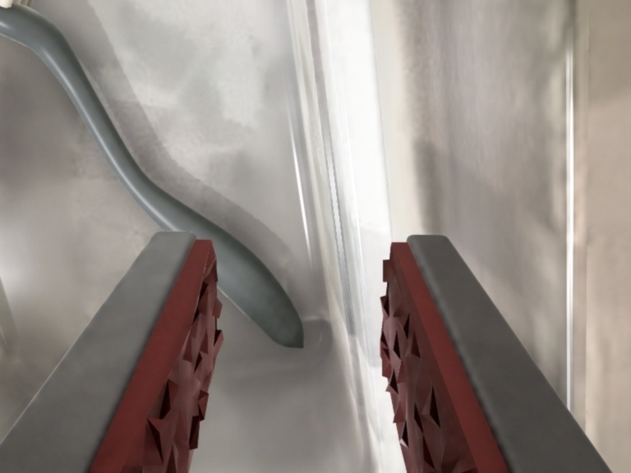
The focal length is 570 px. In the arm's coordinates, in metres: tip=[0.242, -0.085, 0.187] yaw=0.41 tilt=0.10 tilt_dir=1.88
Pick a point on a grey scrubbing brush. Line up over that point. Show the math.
Grey scrubbing brush: pixel (35, 34)
Going straight down, the gripper lands at: (297, 134)
Gap right in the picture ≈ -0.105 m
Gap up in the picture ≈ 0.040 m
Picture right, in the arm's axes = (cos(yaw), sin(yaw)) = (cos(0.41), sin(0.41)) = (0.917, 0.399)
Picture up, in the arm's axes = (-sin(yaw), cos(yaw)) = (-0.399, 0.917)
Move = gap right · picture right + gap up · picture up = -0.105 · (0.917, 0.399) + 0.040 · (-0.399, 0.917) = (-0.112, -0.005) m
Goal = tip + move = (0.242, -0.085) + (-0.112, -0.005) = (0.130, -0.090) m
Length of the move = √((-0.112)² + (-0.005)²) = 0.112 m
Already lined up (within 0.02 m)? 0.112 ≥ 0.02, so no
